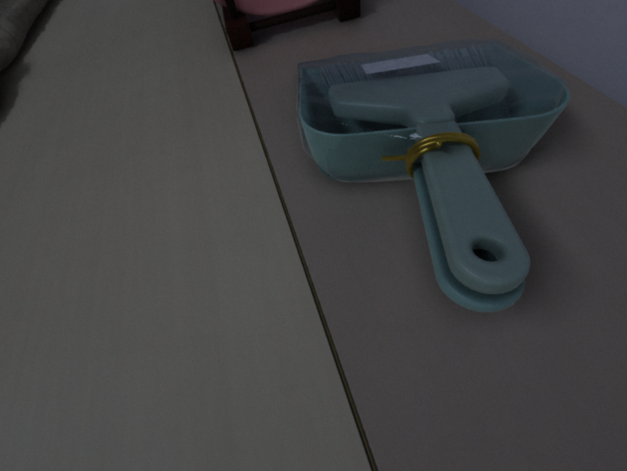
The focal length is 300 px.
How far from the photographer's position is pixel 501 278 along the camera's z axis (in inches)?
3.32

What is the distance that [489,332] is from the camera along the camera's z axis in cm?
12.3

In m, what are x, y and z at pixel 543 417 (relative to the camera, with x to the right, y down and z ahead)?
(0.080, 0.063, 0.108)

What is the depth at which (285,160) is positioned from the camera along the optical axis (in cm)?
18.9

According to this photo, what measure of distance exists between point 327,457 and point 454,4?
34.3 centimetres

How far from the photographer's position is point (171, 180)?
19.1cm

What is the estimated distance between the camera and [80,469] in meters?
0.117

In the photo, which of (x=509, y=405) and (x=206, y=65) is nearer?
(x=509, y=405)

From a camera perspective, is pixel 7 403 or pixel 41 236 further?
pixel 41 236

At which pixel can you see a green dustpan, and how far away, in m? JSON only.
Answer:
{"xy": [416, 118], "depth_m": 0.125}

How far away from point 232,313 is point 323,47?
0.763ft

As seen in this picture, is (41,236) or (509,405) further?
(41,236)

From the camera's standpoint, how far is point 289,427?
11.5 centimetres

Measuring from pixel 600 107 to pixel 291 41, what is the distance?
0.767 ft

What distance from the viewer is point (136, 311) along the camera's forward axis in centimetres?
14.7

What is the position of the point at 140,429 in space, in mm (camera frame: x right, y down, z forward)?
(-69, 76, 121)

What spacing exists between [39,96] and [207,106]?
182 mm

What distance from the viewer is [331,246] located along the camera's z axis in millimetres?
153
